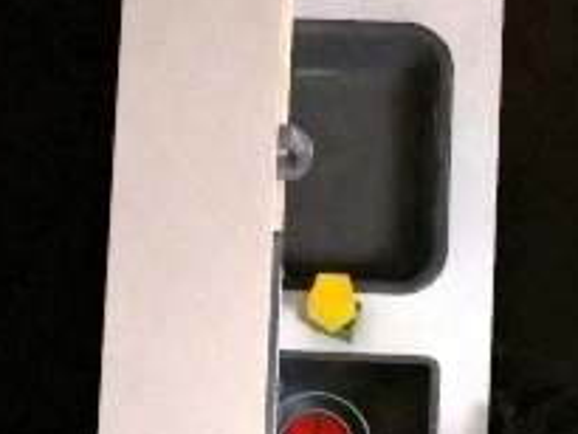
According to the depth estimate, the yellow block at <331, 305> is 437 centimetres from the camera.
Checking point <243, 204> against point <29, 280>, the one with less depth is point <243, 204>.
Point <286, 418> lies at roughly 442 centimetres from the camera.
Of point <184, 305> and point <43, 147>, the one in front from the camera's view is point <184, 305>.
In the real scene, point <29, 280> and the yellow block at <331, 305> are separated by 73 centimetres, point to point.
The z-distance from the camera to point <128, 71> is 410 centimetres.
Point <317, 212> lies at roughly 455 centimetres from the camera.
